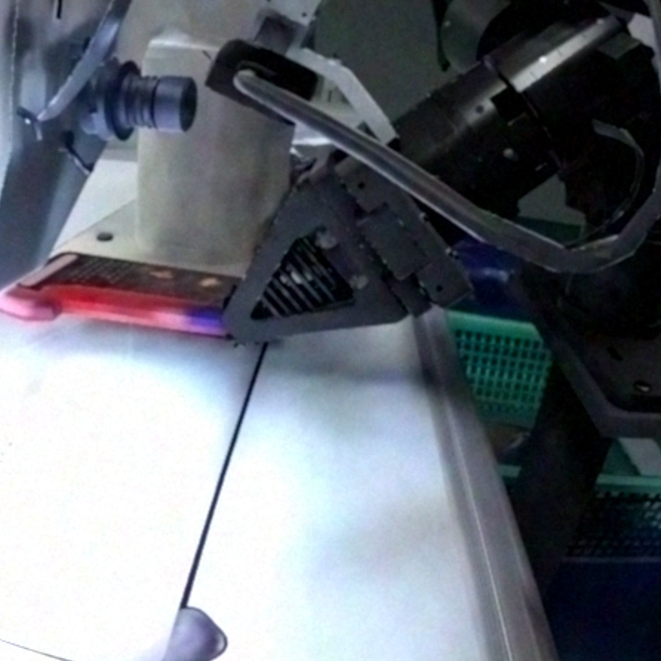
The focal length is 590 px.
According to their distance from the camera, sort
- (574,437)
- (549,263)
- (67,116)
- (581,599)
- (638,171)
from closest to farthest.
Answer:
(549,263) → (67,116) → (638,171) → (574,437) → (581,599)

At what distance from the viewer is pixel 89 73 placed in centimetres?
14.0

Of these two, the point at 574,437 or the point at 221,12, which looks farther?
the point at 574,437

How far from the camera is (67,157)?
16.3cm

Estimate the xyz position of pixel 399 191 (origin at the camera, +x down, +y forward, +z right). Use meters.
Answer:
(-0.045, 0.186, 0.022)

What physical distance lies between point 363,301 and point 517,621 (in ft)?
0.43

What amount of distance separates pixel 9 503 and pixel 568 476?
13.14 inches

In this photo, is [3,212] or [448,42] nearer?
[3,212]

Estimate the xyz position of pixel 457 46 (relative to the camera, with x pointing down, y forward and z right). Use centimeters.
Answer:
(-14.1, 26.2, 6.2)

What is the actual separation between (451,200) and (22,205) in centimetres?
11.9

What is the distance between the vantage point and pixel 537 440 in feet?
1.27

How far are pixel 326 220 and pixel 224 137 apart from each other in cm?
20.5

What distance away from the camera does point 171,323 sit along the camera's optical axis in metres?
0.26

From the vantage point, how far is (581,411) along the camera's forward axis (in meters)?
0.34

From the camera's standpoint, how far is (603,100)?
183 millimetres

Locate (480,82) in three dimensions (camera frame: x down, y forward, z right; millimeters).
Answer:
(-92, 199, 55)

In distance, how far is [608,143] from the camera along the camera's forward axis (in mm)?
289

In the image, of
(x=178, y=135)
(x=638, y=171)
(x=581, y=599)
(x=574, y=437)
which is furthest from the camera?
(x=581, y=599)

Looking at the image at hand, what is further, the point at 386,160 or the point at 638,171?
the point at 638,171

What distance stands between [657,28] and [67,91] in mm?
145

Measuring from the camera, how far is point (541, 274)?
1.322ft

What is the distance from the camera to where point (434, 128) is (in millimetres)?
203

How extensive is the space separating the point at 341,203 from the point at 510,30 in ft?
0.39
